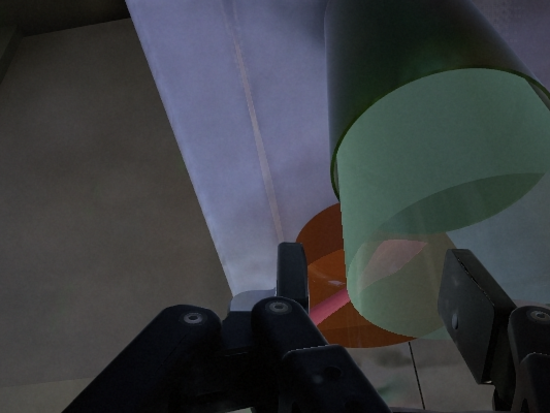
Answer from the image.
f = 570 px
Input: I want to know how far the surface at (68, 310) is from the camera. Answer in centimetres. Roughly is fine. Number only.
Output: 72
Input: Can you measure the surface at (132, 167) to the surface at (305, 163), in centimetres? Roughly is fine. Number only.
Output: 61
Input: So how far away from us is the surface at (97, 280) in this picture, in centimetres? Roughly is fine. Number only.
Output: 75
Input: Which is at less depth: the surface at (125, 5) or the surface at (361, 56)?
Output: surface at (361, 56)
